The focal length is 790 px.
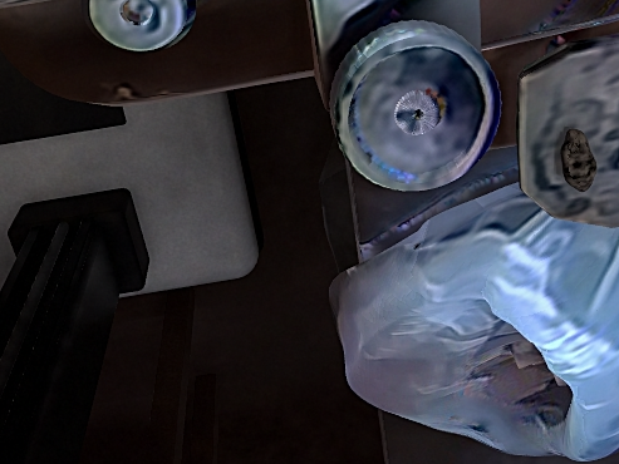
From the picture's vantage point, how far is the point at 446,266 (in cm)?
43.8

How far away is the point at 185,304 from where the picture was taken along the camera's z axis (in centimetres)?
134.8

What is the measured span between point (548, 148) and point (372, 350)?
21.3 centimetres

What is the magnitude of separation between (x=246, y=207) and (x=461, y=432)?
684mm

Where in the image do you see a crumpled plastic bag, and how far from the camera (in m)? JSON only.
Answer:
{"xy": [570, 349], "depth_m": 0.439}

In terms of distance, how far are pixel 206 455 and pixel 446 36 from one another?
3.970ft

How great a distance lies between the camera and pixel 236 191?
1161mm

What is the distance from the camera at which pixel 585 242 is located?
1.486 ft

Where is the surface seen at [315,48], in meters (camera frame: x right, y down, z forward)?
(0.002, -0.057, 0.248)

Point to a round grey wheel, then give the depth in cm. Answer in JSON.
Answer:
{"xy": [404, 131], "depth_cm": 23.5}

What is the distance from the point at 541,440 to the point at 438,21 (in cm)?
39.8

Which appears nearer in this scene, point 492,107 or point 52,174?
point 492,107

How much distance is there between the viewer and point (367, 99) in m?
0.230

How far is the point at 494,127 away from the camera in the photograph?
0.234 meters

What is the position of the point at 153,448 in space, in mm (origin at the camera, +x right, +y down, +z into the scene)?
(-207, 288, 1044)

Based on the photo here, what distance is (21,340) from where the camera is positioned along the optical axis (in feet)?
2.709

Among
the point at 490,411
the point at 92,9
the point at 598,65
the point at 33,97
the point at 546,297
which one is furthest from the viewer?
the point at 33,97

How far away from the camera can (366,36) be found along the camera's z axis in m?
0.233

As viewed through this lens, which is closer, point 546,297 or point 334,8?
point 334,8
